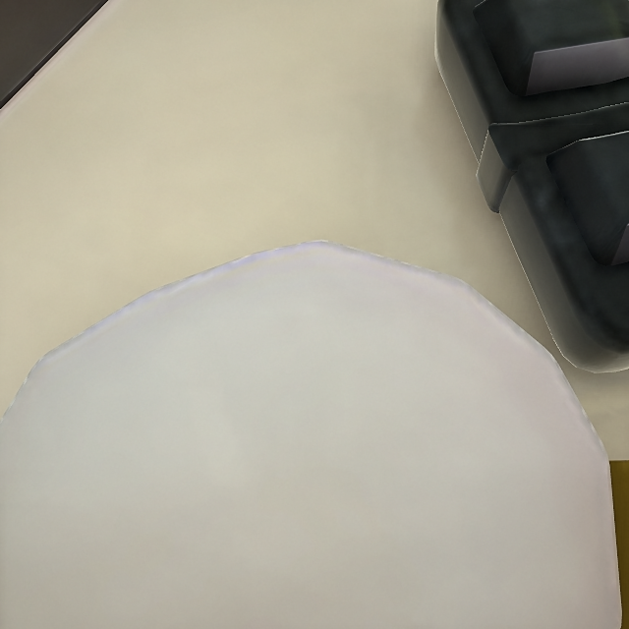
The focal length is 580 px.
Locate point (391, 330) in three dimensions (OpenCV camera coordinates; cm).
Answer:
(0.8, 0.2, 6.1)

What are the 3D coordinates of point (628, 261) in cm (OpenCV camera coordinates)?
(6.6, -1.1, 12.2)

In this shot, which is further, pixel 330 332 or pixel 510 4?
pixel 510 4

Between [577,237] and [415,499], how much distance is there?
91 millimetres

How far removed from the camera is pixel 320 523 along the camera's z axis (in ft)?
0.18

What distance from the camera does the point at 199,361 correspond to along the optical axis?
0.06m

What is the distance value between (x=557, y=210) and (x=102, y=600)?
117 millimetres

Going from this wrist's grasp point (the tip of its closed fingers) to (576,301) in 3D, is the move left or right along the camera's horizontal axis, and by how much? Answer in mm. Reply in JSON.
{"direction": "right", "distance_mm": 56}

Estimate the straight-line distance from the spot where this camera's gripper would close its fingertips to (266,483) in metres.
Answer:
0.02

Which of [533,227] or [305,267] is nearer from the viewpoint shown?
[305,267]

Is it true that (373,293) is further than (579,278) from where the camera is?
No

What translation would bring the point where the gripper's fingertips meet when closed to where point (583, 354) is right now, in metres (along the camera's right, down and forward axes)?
(0.060, -0.016, 0.049)

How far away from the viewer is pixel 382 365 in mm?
60

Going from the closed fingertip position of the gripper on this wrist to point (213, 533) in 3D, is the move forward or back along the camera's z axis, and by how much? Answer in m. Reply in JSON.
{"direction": "back", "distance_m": 0.023}

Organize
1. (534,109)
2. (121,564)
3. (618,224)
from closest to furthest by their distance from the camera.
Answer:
(121,564), (618,224), (534,109)

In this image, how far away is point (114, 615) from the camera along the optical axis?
0.05m

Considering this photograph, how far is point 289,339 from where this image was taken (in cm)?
6.0

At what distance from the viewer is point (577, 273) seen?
0.401 feet

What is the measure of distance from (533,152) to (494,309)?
8.8 cm

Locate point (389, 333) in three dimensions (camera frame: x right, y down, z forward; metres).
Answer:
(0.008, 0.002, 0.061)

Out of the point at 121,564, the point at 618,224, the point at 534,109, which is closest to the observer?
the point at 121,564

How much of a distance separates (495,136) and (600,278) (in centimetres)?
4.3

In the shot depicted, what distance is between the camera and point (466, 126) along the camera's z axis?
162mm

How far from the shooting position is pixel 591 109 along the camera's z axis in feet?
0.46

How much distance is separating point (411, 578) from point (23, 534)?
0.117 ft

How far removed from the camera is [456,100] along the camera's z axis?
16.5 centimetres
